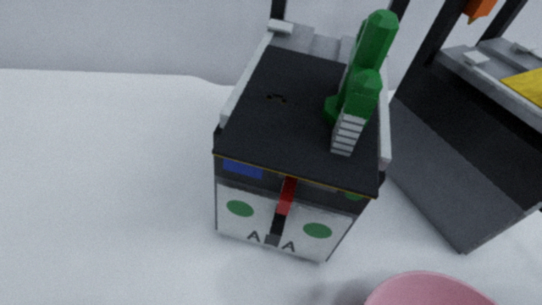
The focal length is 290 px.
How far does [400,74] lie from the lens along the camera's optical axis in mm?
554

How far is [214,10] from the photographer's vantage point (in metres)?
0.42

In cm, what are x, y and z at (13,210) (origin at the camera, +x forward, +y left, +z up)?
(30.6, 26.8, -6.0)

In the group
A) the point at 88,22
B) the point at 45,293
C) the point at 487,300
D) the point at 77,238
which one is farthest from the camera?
the point at 88,22

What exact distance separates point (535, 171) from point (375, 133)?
0.546 ft

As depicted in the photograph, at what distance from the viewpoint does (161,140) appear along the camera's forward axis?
395mm

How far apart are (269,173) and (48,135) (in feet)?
1.06

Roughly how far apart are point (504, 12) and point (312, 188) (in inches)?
12.23

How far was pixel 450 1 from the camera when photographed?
272 millimetres

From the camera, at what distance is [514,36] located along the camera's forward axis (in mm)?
521

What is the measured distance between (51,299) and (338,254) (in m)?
0.27

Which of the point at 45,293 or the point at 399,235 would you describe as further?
the point at 399,235

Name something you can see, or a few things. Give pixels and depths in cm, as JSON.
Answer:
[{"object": "plate", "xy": [269, 143], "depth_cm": 17.6}, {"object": "cactus", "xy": [370, 41], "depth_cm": 15.4}, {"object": "support", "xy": [345, 123], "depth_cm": 16.2}]

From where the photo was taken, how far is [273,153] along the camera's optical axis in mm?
171

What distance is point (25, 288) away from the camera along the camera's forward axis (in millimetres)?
261

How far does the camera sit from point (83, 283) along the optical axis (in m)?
0.27

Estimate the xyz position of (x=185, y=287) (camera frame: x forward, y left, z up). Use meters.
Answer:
(0.279, 0.081, -0.128)

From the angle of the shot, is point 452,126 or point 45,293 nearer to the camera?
point 45,293
